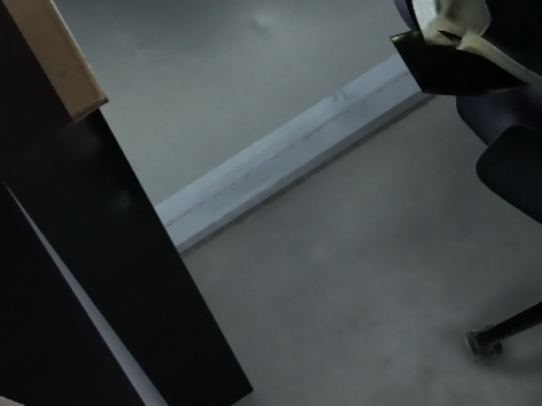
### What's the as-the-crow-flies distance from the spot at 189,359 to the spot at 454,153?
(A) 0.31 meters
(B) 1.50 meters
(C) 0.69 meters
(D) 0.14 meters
C

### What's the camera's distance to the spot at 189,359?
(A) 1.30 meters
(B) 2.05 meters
B

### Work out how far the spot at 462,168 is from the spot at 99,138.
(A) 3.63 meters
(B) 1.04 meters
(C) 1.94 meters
B

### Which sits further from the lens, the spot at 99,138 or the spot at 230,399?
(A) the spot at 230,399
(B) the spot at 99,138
A

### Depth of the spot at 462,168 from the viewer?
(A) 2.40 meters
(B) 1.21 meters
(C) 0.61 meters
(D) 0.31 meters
A

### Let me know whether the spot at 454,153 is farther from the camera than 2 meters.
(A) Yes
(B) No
A

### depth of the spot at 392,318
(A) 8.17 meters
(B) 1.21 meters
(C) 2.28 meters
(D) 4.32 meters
C

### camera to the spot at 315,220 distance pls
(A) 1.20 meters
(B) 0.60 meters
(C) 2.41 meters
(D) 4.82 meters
C

